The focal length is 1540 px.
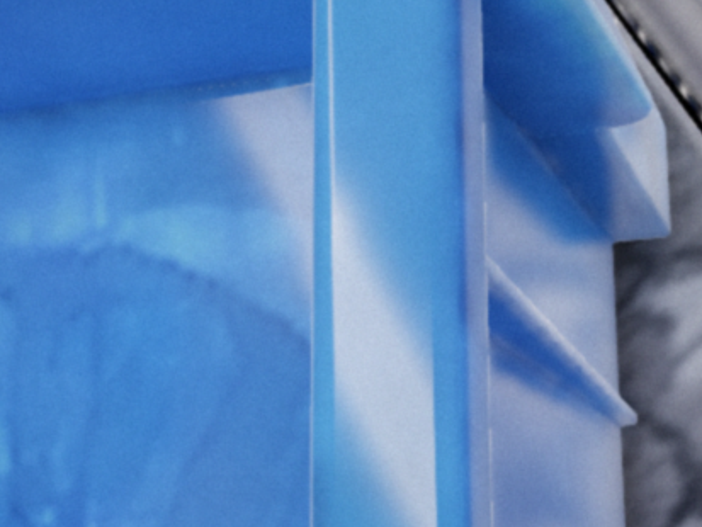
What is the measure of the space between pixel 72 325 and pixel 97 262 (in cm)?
1.1

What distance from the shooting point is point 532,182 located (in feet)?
0.568

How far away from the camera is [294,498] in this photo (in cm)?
22.7

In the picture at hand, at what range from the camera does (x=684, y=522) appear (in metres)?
0.209

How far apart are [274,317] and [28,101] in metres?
0.058

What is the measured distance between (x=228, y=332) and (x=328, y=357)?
13.0 cm

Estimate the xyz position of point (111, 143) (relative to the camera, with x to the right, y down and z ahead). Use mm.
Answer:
(-39, -20, 252)

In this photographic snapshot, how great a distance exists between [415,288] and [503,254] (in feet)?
0.173

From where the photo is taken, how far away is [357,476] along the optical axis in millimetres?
105

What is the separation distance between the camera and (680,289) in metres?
0.216

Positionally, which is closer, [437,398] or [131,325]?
[437,398]

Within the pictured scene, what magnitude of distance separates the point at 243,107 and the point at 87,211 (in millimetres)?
31

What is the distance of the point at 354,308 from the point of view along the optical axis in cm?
10.8

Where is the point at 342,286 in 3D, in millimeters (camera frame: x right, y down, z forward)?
(-1, 2, 108)

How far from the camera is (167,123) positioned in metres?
0.249

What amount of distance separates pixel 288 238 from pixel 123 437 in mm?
41

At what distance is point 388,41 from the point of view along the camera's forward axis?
0.365 feet

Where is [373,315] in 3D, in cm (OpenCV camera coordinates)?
(0.2, 0.4, 10.7)

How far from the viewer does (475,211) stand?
0.361 feet
